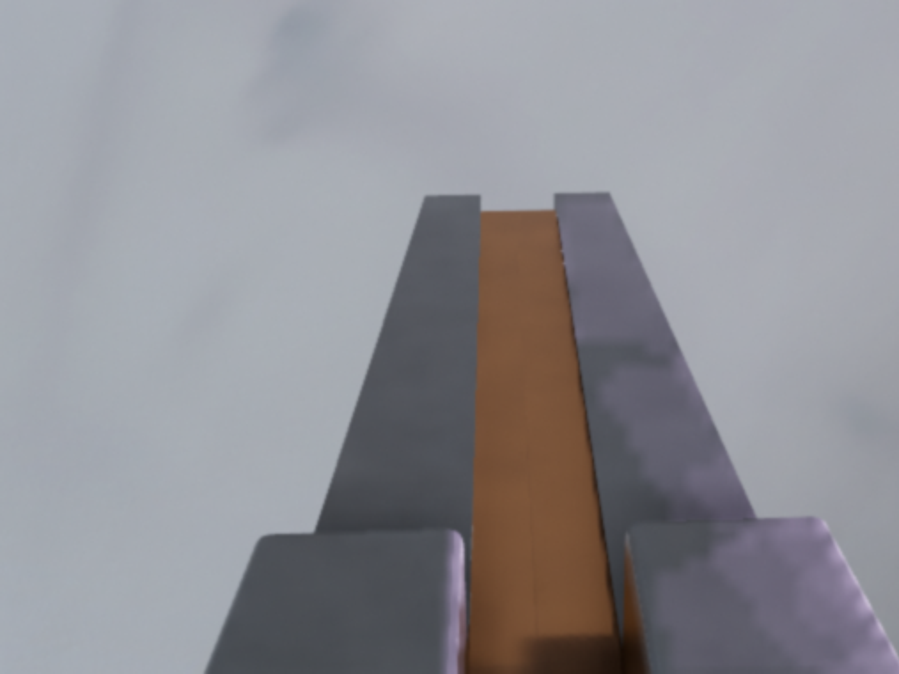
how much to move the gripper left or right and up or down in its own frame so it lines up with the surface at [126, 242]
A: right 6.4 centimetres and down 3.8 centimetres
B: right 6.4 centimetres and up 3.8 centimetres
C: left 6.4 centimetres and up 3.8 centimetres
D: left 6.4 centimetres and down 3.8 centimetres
D

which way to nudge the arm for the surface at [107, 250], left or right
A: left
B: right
A

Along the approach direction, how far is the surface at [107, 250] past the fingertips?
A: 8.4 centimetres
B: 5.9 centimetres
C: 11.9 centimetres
C

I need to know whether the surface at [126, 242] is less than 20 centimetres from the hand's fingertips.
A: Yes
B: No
A

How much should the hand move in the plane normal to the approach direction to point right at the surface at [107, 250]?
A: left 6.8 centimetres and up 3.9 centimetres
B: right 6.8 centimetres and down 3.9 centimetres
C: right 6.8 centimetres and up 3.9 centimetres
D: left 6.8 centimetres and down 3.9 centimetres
D

